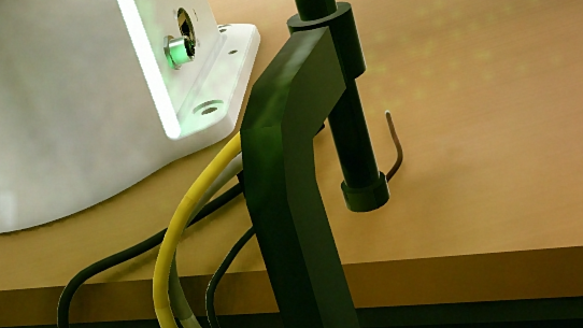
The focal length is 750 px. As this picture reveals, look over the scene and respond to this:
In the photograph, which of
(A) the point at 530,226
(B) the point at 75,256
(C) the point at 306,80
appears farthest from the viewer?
(B) the point at 75,256

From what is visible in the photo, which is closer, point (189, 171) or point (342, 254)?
point (342, 254)

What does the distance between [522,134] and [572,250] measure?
73 mm

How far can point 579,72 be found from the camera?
314 millimetres

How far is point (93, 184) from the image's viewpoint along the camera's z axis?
340 millimetres

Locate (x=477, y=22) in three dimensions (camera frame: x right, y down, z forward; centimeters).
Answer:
(9.8, -7.5, 39.8)

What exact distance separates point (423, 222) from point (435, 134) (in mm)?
61

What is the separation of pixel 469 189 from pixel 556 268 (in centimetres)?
4.6

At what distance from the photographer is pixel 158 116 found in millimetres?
350

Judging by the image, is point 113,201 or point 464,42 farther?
point 464,42

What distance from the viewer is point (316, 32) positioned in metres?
0.234

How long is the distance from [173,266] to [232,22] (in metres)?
0.316

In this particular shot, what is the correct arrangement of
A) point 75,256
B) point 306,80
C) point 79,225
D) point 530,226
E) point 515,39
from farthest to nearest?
point 515,39 → point 79,225 → point 75,256 → point 530,226 → point 306,80

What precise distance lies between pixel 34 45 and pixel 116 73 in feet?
0.120

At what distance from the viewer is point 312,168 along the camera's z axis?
0.213 metres

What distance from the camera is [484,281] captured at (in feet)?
0.773

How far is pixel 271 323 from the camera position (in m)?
0.263

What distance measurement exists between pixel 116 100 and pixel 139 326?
0.354ft

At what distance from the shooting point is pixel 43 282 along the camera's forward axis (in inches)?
11.64

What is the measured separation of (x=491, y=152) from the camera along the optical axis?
280mm

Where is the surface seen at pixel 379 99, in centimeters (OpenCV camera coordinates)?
(4.1, -3.0, 35.0)

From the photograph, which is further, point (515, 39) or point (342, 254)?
point (515, 39)

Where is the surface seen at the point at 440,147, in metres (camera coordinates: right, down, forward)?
(0.058, -0.006, 0.294)
